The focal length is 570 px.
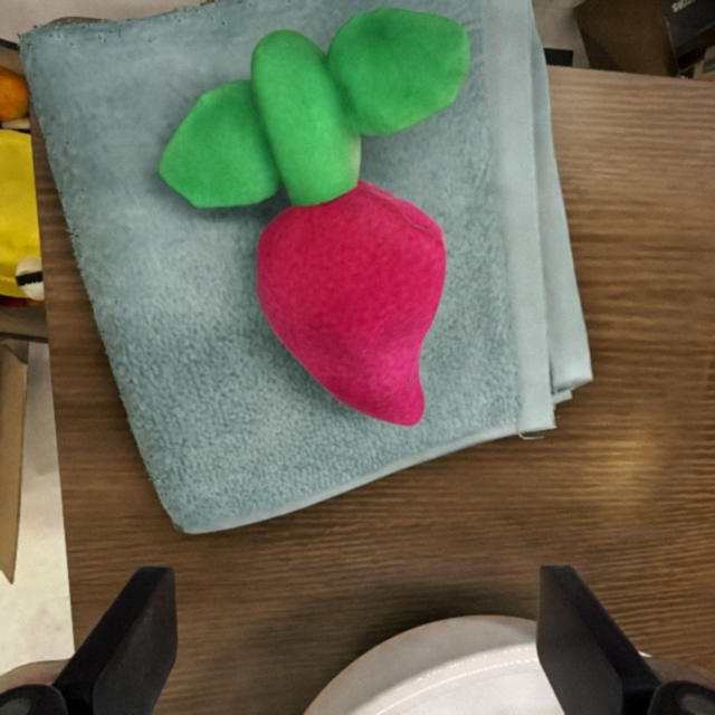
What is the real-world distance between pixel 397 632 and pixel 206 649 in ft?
0.276

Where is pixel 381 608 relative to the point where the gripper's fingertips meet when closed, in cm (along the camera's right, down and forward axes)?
(1.2, 6.0, 12.2)

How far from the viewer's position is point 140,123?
0.564 ft

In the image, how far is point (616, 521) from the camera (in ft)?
0.880

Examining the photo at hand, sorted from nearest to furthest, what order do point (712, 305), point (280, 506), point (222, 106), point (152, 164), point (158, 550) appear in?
point (222, 106)
point (152, 164)
point (280, 506)
point (158, 550)
point (712, 305)

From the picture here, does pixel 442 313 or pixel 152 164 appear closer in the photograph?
pixel 152 164

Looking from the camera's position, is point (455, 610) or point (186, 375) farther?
point (455, 610)

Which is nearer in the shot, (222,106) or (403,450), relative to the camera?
(222,106)

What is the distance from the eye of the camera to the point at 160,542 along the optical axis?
22.8cm

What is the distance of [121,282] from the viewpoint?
0.599ft

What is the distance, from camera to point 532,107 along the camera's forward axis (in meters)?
0.188

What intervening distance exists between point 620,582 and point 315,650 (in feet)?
0.493

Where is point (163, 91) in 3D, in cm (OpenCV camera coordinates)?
(-5.8, -8.0, 17.1)

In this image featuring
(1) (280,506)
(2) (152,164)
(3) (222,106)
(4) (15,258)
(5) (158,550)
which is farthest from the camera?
(4) (15,258)

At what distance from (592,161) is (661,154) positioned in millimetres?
31

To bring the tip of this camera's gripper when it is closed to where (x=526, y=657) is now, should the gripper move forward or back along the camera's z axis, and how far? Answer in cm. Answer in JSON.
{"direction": "forward", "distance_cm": 5.2}

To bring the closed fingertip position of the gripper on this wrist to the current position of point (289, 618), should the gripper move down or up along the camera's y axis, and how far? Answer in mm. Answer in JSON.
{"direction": "down", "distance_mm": 61}

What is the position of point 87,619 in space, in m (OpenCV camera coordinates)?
(-0.109, 0.105, 0.229)

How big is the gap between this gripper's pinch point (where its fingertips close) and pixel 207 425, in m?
0.086

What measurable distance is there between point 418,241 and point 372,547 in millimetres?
149

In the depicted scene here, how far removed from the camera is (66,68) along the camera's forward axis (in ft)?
0.530

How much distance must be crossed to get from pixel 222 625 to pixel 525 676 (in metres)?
0.146

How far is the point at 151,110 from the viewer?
0.564 feet

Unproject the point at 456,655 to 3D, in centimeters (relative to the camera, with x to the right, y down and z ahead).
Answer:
(3.5, 10.5, 20.0)

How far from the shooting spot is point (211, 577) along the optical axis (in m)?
0.235

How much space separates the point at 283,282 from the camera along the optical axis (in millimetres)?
156

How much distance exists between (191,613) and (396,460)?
10.9 centimetres
